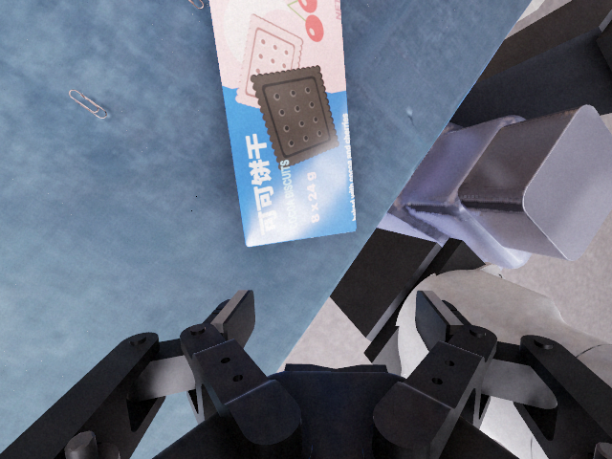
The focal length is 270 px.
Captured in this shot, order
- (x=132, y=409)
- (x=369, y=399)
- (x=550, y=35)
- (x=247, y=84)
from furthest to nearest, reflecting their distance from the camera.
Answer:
(x=550, y=35) > (x=247, y=84) > (x=132, y=409) > (x=369, y=399)

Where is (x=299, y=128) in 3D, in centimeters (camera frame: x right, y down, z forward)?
(-0.4, -7.9, 21.5)

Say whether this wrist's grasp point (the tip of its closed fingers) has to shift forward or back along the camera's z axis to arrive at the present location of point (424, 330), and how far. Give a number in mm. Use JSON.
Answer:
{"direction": "back", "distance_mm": 23}

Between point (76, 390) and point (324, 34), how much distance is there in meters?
0.245

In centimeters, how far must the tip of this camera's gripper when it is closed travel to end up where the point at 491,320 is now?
16.6

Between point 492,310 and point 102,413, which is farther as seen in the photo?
point 492,310

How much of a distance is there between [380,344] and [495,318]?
12.1 centimetres

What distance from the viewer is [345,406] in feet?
0.221

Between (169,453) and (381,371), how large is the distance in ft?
0.181

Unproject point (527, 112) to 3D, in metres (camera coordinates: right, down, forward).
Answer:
(0.423, -0.223, 0.496)

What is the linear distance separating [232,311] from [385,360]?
0.238 m

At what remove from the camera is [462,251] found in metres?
0.302

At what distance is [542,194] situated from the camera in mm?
328

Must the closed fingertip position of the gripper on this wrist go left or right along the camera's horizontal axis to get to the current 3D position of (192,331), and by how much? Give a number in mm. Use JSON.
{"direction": "left", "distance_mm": 56}

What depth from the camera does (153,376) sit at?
0.097 metres

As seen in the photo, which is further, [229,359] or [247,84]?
[247,84]

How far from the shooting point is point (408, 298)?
11.65 inches

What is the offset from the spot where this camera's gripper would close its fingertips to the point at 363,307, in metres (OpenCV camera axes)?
(0.060, 0.061, 0.200)

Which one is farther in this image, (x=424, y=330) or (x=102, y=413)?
(x=424, y=330)

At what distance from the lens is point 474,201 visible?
0.392 meters

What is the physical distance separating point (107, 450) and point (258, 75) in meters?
0.214

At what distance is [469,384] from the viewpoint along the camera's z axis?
0.066 m

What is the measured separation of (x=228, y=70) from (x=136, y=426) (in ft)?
0.677

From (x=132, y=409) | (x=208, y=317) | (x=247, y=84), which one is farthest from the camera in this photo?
(x=247, y=84)

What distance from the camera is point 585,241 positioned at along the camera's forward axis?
1.169 feet

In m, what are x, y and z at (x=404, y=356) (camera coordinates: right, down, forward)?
(0.109, 0.137, 0.290)

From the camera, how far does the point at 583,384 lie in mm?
68
